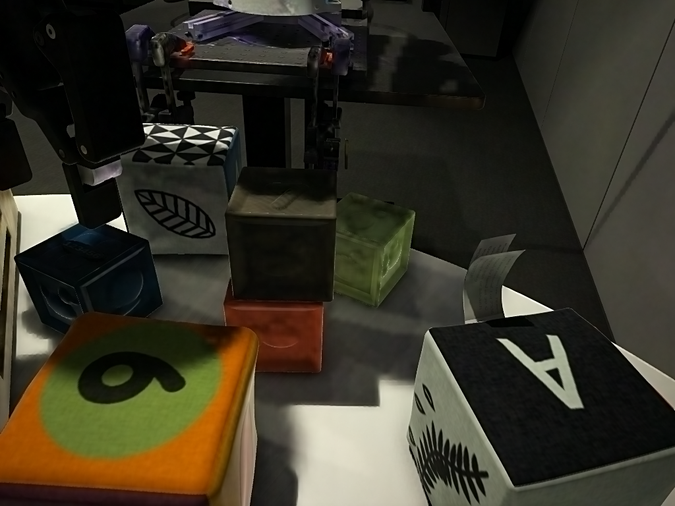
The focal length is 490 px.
Input: Depth of the dark cube at (291, 242) from the viewer in centimeters?
Output: 24.6
Input: Can you tell if point (555, 244) is closer to the camera than point (322, 367)?
Output: No
Input: From the camera, how far is point (376, 505) in centimeters?
Output: 23.0
Input: I want to know how far point (275, 24) is from the camera. Use centimeters.
Output: 83.1
Input: 10 centimeters: is point (146, 176) farther than that from the camera?
Output: Yes
